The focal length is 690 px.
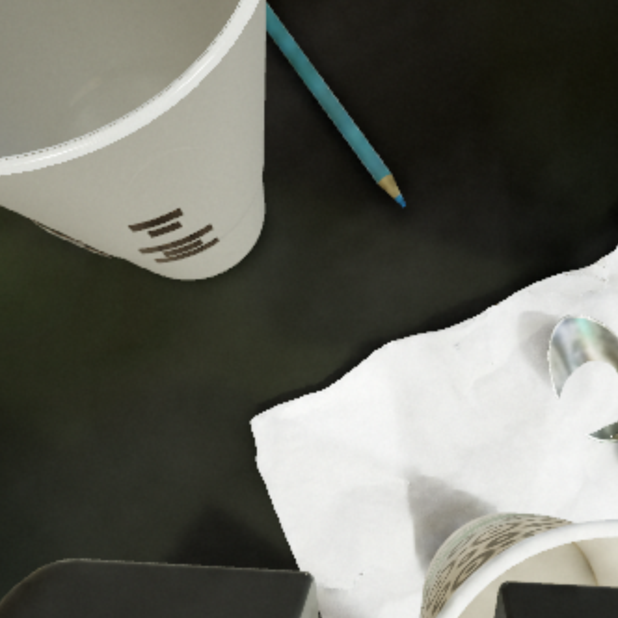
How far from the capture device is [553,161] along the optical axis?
0.942 ft

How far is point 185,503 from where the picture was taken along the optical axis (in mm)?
272

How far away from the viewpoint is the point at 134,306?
28.5 centimetres

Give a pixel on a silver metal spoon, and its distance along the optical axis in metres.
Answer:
(589, 339), 0.257 metres

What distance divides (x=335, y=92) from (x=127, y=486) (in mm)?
180

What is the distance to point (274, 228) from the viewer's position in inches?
11.33

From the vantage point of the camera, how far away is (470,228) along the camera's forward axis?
28.4 centimetres

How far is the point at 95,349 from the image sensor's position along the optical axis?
0.283m

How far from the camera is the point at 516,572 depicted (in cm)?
22.2

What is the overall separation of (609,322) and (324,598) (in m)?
0.155

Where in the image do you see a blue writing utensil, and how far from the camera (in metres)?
(339,121), 0.287 metres

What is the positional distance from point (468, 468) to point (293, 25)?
20.1 centimetres

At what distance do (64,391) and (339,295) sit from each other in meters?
0.111

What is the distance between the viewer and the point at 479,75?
0.295 m

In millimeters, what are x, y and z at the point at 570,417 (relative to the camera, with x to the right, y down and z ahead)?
(102, 43, 256)

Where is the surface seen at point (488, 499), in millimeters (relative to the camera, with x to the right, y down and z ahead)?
(69, 73, 256)
